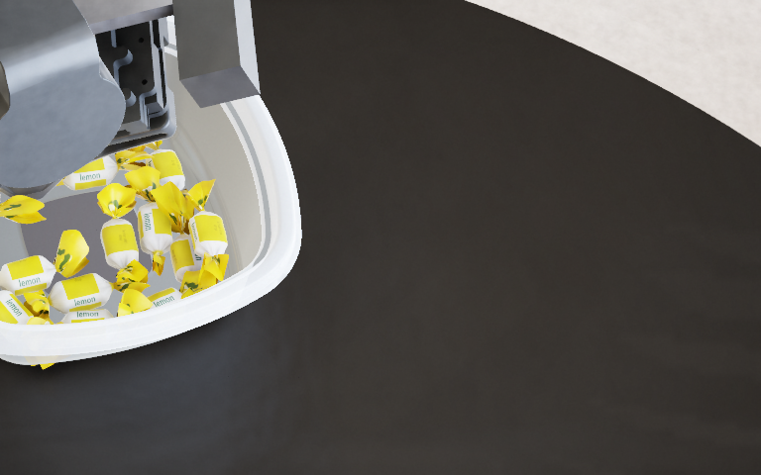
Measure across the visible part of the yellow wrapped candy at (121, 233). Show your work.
Actual span ~ 1.5 cm
Endpoints: (101, 237), (134, 232)
Apparent span = sqrt((134 - 101)**2 + (237 - 232)**2) = 33 px
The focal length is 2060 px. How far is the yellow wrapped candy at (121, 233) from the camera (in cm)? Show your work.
Depth = focal length * actual span / apparent span = 2060 * 1.5 / 33 = 93.6 cm
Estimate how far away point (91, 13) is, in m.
0.822
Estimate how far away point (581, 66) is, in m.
1.053
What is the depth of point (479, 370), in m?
0.939
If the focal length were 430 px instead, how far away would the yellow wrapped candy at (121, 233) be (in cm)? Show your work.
Depth = focal length * actual span / apparent span = 430 * 1.5 / 33 = 19.5 cm
